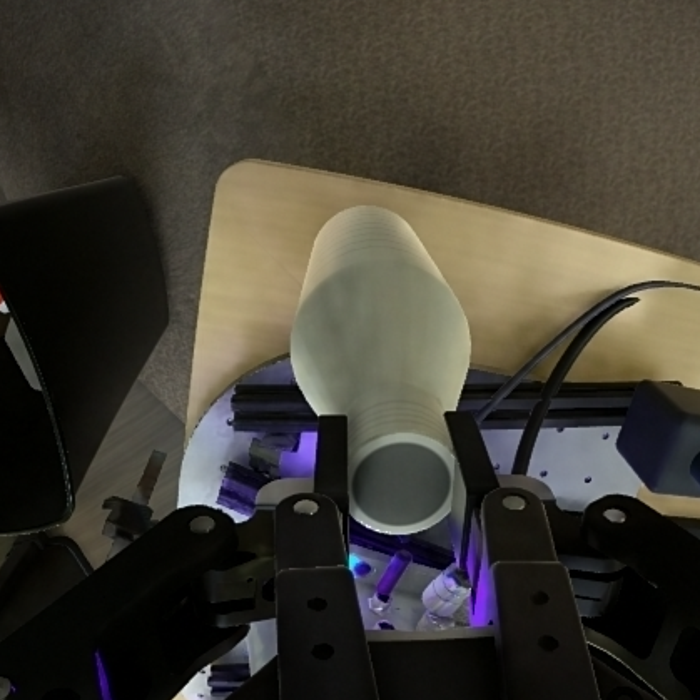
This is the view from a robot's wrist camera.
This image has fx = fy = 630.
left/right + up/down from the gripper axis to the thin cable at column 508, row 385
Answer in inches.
3.8 in to the right, 3.6 in down
